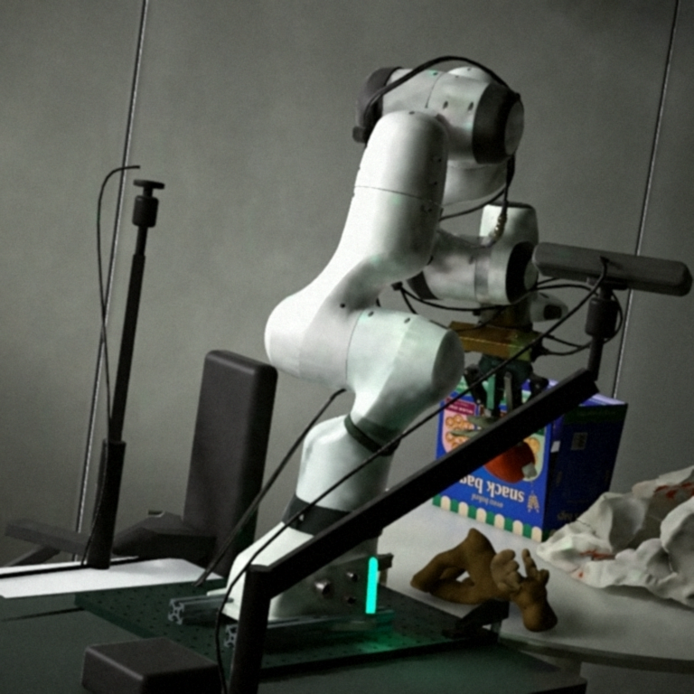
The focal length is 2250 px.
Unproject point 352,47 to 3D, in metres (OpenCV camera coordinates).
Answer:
(0.010, -0.516, 3.869)

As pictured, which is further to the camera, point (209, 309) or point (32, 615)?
point (209, 309)

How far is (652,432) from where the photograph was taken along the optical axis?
13.846 ft

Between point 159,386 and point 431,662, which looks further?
point 159,386

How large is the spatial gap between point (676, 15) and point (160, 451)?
122.0 centimetres

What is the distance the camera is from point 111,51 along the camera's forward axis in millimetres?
3725

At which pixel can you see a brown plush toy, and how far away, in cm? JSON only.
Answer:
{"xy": [508, 582], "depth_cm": 304.5}

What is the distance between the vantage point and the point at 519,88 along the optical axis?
3.991 m

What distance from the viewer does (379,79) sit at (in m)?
2.861

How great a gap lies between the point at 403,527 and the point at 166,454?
0.550 m

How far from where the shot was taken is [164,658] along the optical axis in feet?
8.019

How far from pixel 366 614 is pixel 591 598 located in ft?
1.914

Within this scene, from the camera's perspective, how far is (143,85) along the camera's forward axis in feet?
12.317

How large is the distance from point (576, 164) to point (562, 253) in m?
1.638

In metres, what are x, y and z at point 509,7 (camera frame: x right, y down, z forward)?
(0.285, -0.597, 3.955)

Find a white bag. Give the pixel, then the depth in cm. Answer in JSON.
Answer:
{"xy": [632, 524], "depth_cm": 343.3}

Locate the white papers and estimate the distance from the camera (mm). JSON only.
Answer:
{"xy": [130, 574], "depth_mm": 2932}

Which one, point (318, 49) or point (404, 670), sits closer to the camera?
point (404, 670)

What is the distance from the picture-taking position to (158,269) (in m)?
3.825

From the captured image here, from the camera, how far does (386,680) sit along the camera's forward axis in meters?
2.653
